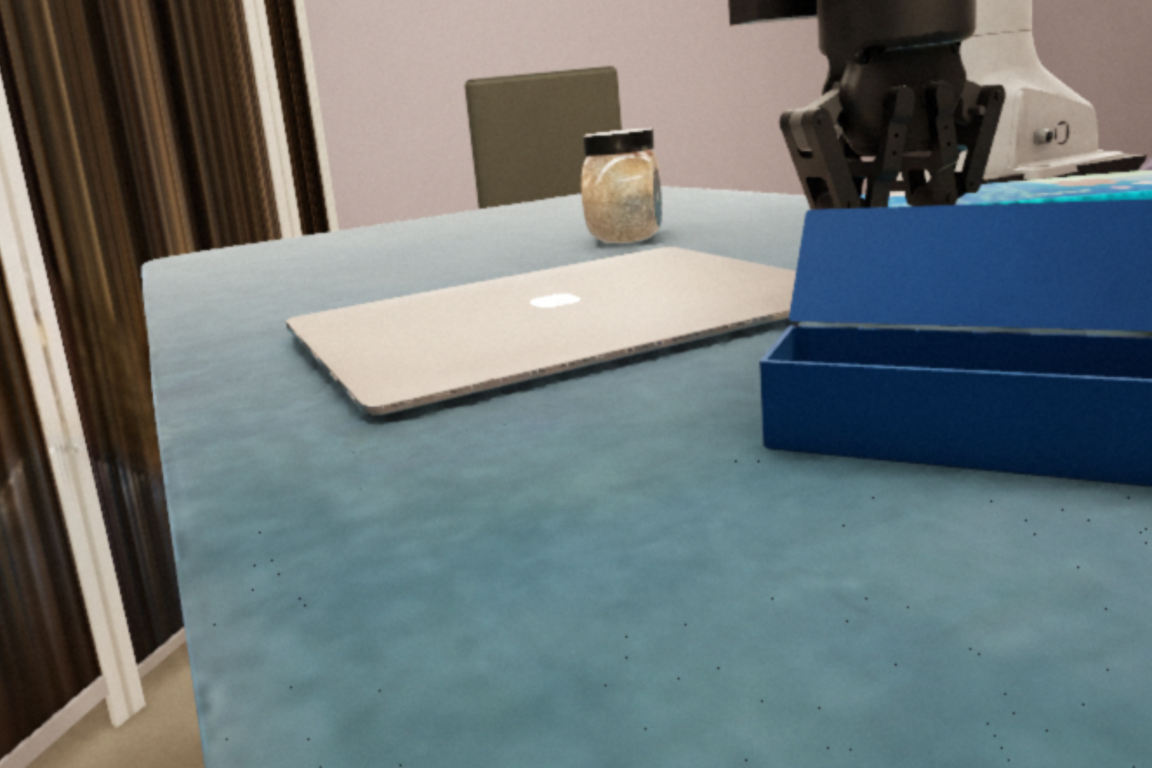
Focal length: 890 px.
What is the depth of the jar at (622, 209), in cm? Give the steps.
Real span ≈ 8.0 cm
Edges: (617, 155), (626, 243)
Span in pixels = √((626 - 617)² + (243 - 155)²) = 88 px
Depth = focal length · real span / span in pixels = 890 · 8.0 / 88 = 80.9 cm
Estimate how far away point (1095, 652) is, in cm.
19.8
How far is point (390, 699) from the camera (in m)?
0.208
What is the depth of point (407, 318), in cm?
54.4
